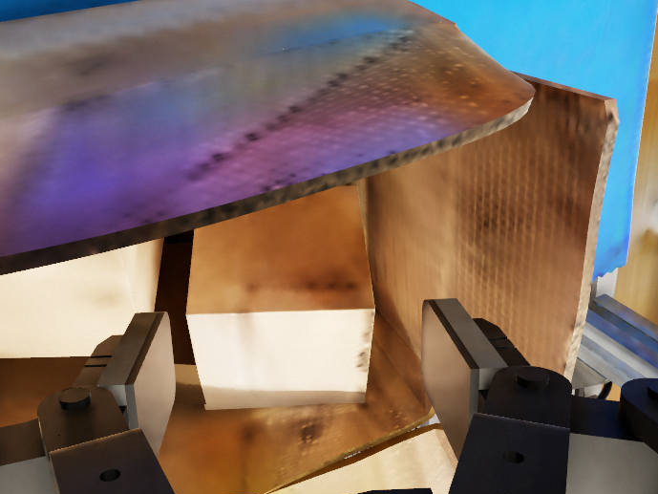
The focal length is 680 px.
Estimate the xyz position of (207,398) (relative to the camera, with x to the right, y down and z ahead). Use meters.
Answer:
(-0.036, 0.045, 0.201)

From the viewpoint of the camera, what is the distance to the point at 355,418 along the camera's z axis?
20.2 centimetres

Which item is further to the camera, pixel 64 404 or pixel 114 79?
pixel 114 79

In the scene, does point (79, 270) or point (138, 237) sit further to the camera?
point (79, 270)

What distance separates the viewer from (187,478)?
188 millimetres

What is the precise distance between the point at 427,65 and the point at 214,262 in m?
0.083

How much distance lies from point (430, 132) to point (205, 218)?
0.041 meters

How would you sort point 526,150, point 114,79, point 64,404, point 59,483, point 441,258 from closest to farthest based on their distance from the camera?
point 59,483
point 64,404
point 114,79
point 526,150
point 441,258

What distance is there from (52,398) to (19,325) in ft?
0.260

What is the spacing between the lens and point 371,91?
124 millimetres

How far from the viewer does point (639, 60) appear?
0.357m

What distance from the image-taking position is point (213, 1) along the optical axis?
19.5cm

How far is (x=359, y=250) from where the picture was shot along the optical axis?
0.622ft

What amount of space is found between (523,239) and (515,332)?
2.5 centimetres

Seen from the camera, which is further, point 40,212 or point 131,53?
point 131,53

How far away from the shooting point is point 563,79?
13.34 inches

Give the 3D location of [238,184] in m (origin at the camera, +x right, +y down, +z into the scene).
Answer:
(-0.014, -0.009, 0.101)

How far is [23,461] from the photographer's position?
0.330 ft

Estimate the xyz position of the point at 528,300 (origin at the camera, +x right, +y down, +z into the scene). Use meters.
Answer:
(0.045, 0.012, 0.159)

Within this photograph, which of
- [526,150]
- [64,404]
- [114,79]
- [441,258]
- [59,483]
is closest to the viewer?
[59,483]

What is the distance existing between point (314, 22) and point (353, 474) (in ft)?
0.399

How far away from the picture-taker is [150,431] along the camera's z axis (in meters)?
0.127
